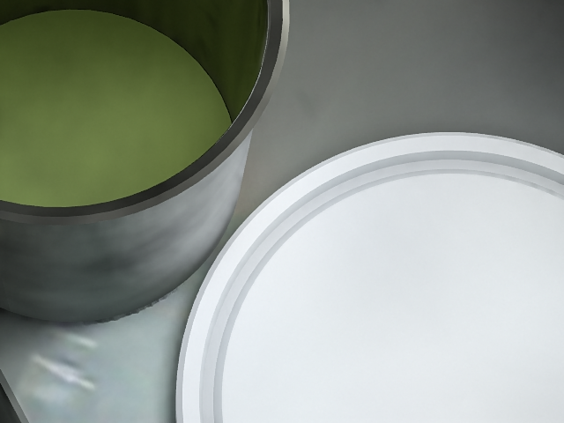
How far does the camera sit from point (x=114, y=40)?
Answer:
about 108.0 cm
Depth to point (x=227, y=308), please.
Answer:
about 103.1 cm
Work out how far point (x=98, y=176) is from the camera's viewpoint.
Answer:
about 105.5 cm
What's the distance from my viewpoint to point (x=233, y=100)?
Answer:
about 105.3 cm
